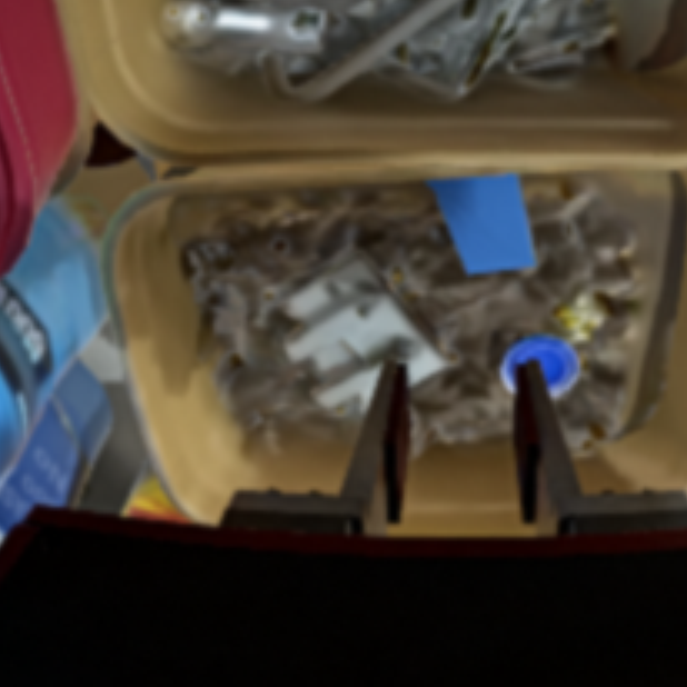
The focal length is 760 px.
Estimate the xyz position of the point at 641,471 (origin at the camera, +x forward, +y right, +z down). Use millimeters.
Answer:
(285, 116, 54)

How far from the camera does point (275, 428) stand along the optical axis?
0.343 m

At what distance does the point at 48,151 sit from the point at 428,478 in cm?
19.6

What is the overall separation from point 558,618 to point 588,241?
0.591 ft

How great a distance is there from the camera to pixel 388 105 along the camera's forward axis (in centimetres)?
21.6

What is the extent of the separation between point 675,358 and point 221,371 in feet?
0.602

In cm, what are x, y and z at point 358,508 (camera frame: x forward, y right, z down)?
(13.9, 0.2, 3.0)

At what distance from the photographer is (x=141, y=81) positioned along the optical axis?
21.9cm

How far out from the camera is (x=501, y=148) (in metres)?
0.196

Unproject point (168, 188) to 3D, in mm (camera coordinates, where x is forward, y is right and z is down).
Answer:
(217, -52, -44)

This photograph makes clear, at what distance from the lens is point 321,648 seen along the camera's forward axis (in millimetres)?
104

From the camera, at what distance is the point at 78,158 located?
218 millimetres

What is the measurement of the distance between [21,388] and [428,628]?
0.213m

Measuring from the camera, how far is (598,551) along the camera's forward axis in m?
0.117

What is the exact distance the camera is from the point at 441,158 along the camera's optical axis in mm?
199

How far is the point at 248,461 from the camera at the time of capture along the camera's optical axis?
1.072 feet

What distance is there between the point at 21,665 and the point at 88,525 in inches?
1.36
